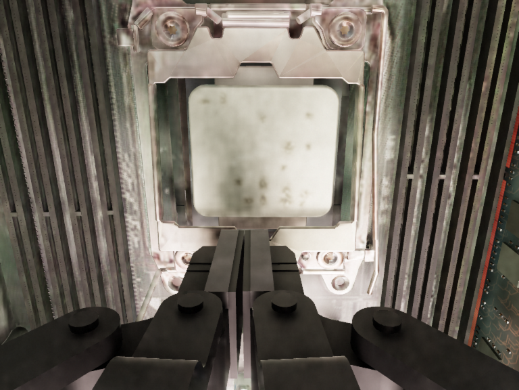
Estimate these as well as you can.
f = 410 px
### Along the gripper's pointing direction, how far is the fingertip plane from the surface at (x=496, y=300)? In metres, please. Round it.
0.01 meters

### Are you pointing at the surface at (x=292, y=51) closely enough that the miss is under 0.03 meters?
no

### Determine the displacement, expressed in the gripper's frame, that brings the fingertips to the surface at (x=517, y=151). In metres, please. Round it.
right: 0.08 meters, up: 0.03 meters and forward: 0.01 meters

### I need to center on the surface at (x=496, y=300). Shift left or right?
right

